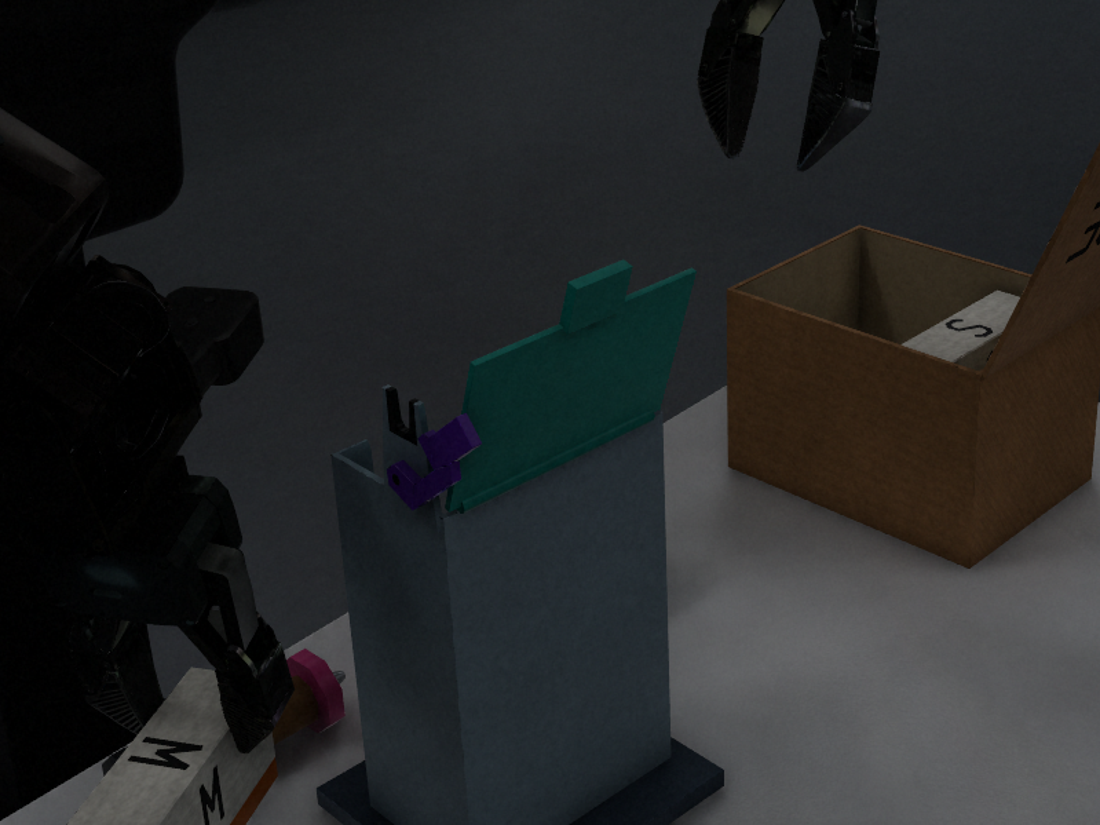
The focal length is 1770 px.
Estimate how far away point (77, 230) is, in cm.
73.6
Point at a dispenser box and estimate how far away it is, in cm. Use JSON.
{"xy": [561, 693], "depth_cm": 94.7}
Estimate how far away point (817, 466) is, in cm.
130.0
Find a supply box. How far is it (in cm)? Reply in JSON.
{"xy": [942, 440], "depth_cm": 120.7}
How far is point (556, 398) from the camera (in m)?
0.858
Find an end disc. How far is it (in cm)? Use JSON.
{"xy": [307, 663], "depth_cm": 107.4}
